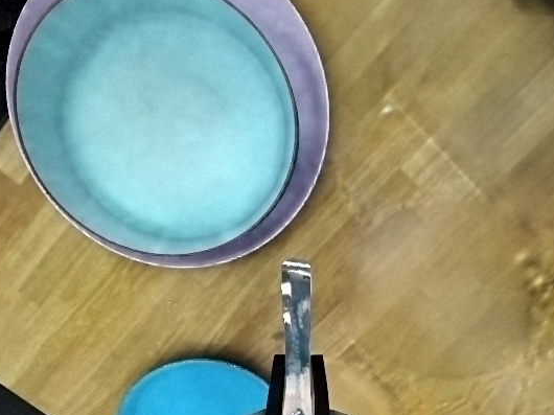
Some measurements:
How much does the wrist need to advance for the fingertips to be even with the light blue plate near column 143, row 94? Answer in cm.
6 cm.
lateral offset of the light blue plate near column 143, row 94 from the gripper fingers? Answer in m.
Left 0.12 m.
